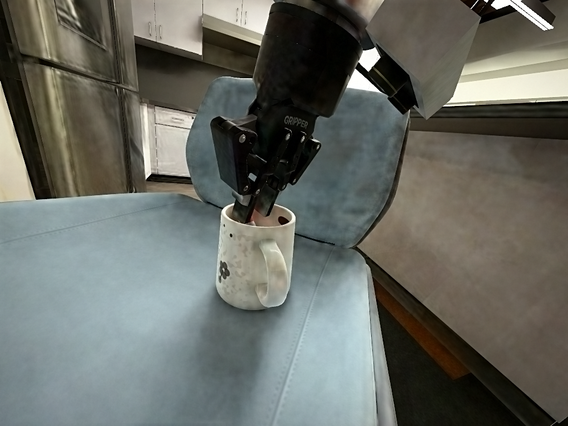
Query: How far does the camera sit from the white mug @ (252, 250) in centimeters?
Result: 20.8
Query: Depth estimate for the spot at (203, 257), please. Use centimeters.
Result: 31.3
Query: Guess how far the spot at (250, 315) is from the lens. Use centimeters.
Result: 22.4
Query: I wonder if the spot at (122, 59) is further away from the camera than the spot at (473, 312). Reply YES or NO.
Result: YES
